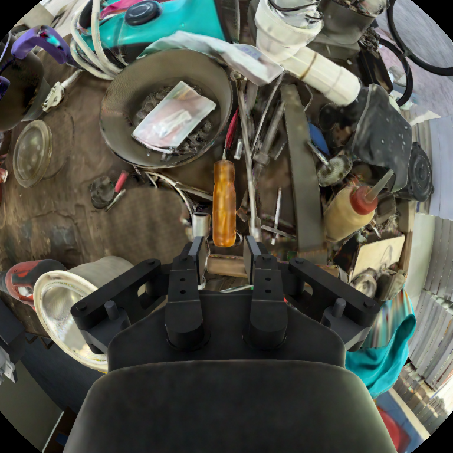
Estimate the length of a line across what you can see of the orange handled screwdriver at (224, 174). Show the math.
True size ≈ 2.2 cm
Edges: (213, 174), (234, 175)
Size in pixels = √((234 − 213)² + (175 − 174)²) = 21 px
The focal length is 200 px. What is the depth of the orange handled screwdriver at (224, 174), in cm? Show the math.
Distance from the camera = focal length × true size / size in pixels = 200 × 2.2 / 21 = 21.0 cm
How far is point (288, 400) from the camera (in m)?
0.02
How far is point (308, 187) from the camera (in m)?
0.20
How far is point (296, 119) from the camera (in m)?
0.19
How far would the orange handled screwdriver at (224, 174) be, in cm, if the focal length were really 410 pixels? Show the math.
Distance from the camera = focal length × true size / size in pixels = 410 × 2.2 / 21 = 43.0 cm
